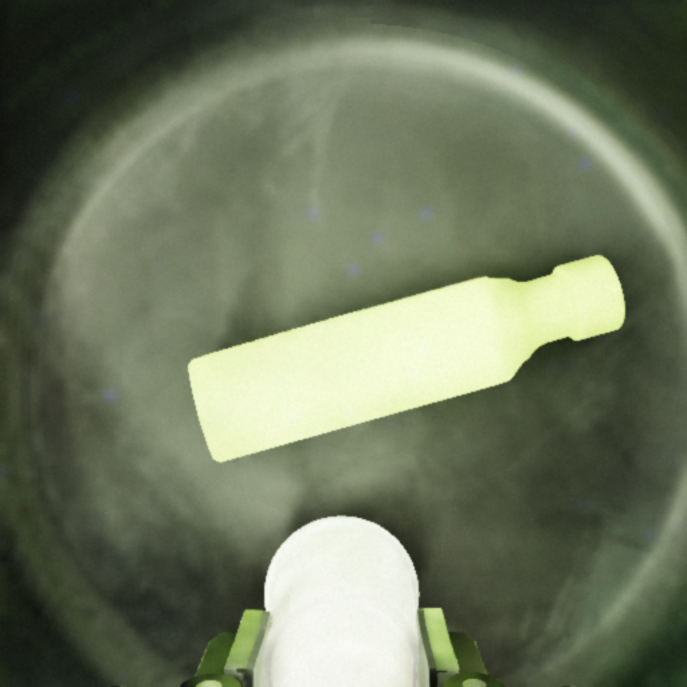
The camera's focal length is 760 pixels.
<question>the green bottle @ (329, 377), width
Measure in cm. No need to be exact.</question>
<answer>approx. 3 cm</answer>
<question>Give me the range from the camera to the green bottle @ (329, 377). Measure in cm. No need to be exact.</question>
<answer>approx. 20 cm</answer>
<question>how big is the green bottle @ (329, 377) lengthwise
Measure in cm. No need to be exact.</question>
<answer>approx. 12 cm</answer>
